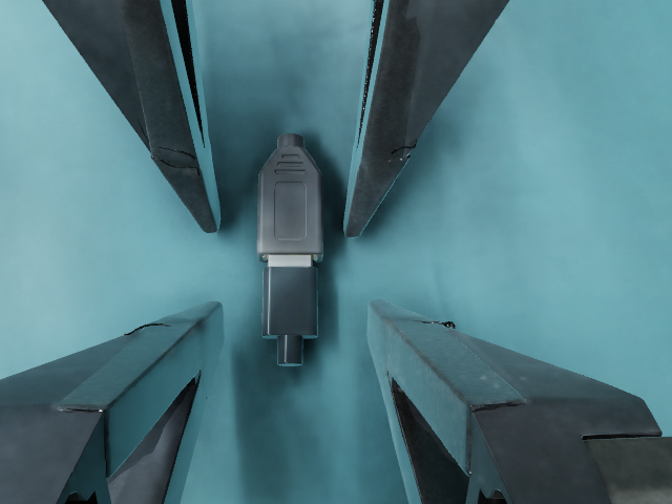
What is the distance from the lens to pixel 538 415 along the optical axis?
0.294ft

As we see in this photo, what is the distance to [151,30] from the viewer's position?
5.22 inches

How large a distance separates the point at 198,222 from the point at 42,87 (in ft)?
0.22

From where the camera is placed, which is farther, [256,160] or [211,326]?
[256,160]

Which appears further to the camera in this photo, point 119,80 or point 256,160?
point 256,160

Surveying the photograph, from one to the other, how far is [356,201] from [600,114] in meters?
0.08

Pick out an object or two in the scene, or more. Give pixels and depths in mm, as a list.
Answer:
- dark grey usb connector (285, 228): 173 mm

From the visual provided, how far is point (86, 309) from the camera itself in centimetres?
17.5

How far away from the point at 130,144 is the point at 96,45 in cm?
5.7

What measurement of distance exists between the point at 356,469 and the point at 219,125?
0.337ft

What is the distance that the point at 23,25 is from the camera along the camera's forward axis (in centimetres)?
19.8

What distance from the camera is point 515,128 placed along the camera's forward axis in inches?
7.73

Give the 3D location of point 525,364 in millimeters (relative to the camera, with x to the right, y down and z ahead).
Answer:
(31, 18, 109)

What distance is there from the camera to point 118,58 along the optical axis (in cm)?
13.7

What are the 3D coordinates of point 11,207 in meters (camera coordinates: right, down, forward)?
(-0.090, -0.012, 0.182)

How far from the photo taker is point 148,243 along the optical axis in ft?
0.59

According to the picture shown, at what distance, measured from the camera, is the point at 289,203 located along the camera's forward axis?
0.575 ft

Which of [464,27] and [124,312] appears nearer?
[464,27]
